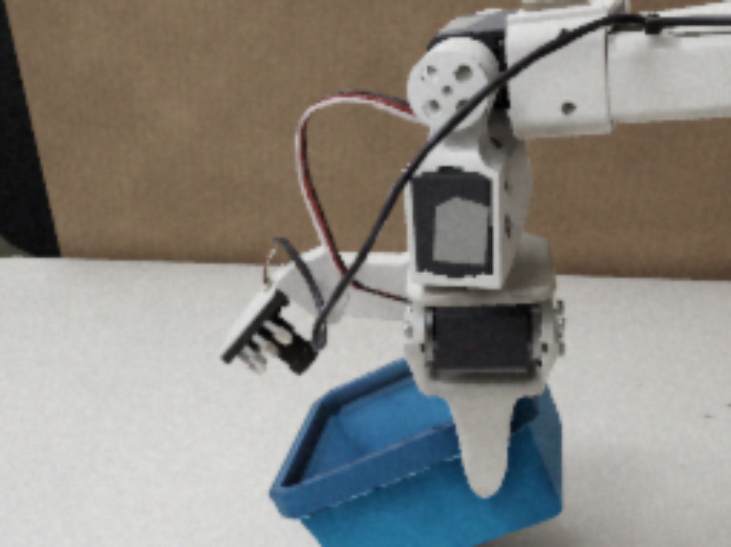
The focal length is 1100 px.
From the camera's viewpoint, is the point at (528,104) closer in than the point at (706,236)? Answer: yes
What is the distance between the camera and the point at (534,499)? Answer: 43.1 centimetres, roughly.
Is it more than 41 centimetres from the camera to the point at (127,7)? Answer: yes
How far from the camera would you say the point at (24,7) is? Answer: The point at (24,7) sits about 80.9 centimetres away.
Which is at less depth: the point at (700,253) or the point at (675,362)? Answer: That would be the point at (675,362).
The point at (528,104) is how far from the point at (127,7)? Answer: roughly 52.6 centimetres
